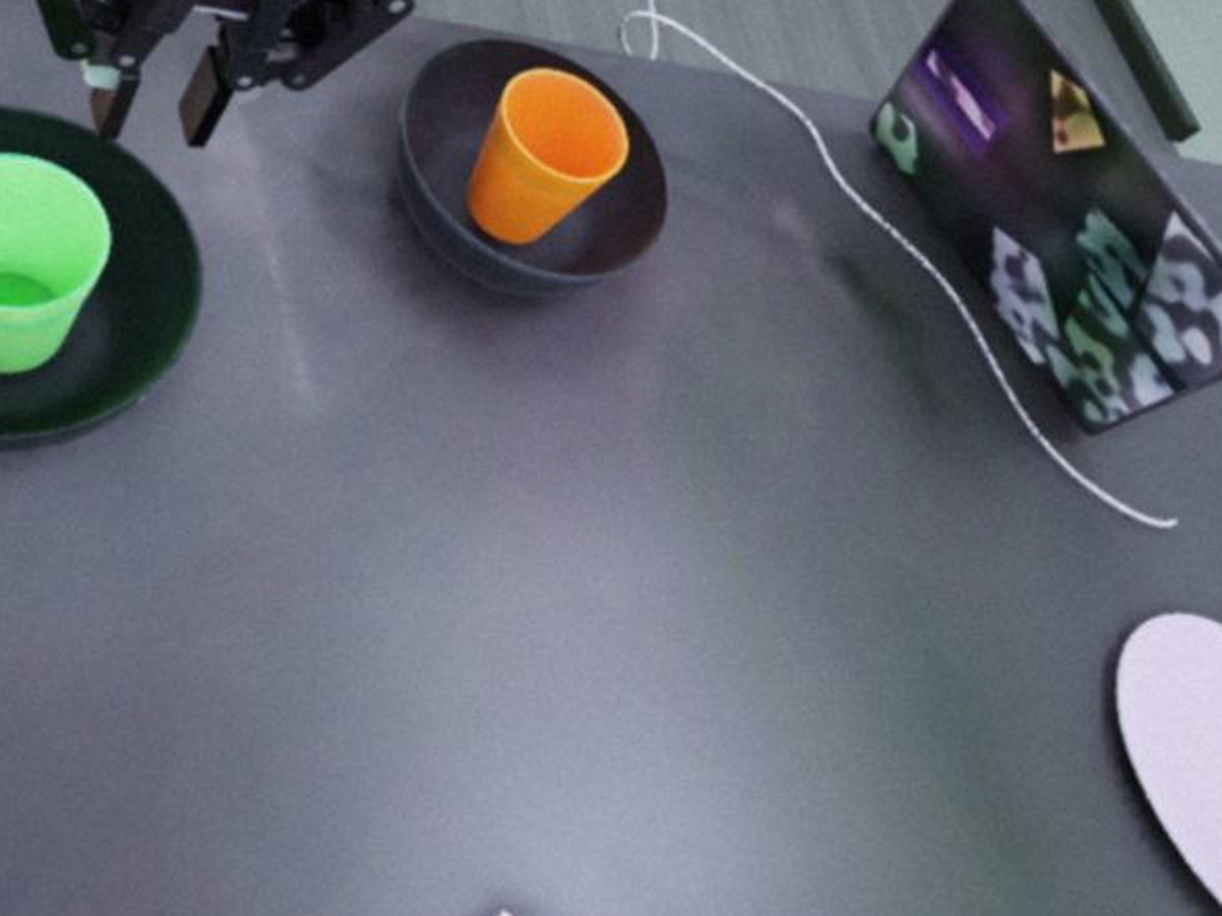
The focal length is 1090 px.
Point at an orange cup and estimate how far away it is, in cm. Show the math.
Pixel: (567, 143)
Opposite edges: (473, 217), (599, 91)
Span in the image = sqrt((599 - 473)**2 + (217 - 91)**2) = 178 px
Real span ~ 10.4 cm
Depth = focal length * real span / span in the image = 1090 * 10.4 / 178 = 63.7 cm
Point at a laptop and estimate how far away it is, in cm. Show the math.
Pixel: (1049, 154)
Opposite edges: (926, 37), (1193, 392)
Span in the image = sqrt((1193 - 926)**2 + (392 - 37)**2) = 444 px
Real span ~ 28.4 cm
Depth = focal length * real span / span in the image = 1090 * 28.4 / 444 = 69.7 cm
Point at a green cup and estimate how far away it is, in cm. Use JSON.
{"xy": [42, 255], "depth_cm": 52.6}
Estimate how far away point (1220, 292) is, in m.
0.61
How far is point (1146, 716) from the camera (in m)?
0.69
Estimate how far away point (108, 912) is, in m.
0.44
